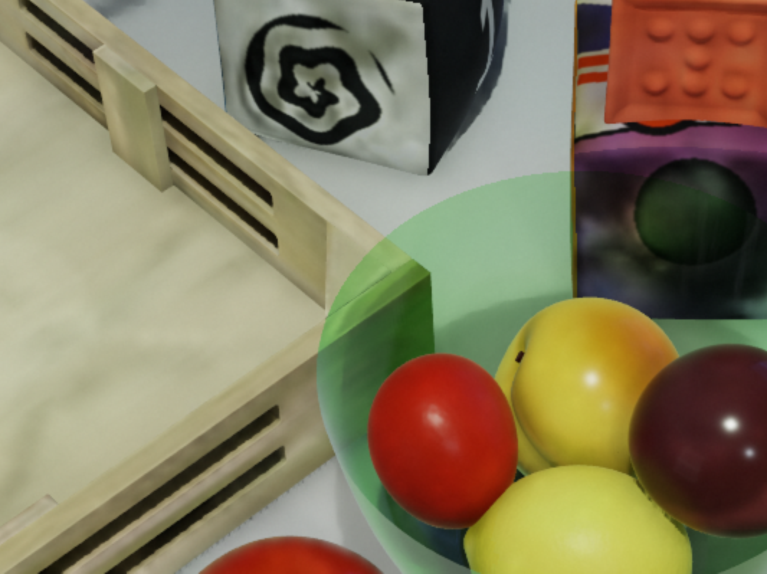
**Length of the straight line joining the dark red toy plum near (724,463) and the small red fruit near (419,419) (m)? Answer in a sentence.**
As the crow flies, the dark red toy plum near (724,463) to the small red fruit near (419,419) is 0.086 metres.

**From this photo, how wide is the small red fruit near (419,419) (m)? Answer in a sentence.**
The physical width of the small red fruit near (419,419) comes out to 0.046 metres.

